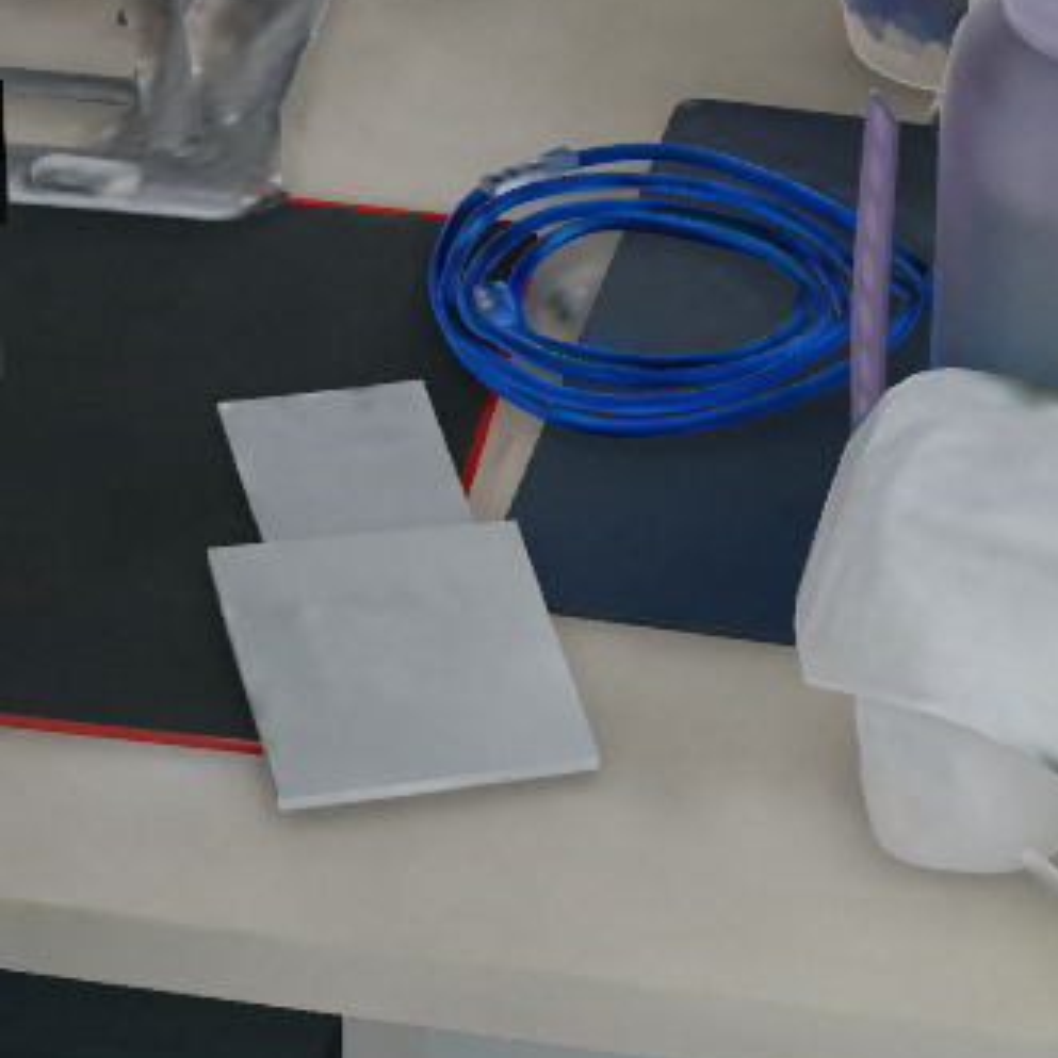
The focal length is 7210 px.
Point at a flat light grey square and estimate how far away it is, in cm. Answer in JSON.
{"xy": [413, 660], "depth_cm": 206.1}
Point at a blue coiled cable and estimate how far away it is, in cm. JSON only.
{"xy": [660, 218], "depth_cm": 226.0}
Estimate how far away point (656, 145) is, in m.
2.275
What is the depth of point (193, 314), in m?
2.214
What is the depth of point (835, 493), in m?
2.029
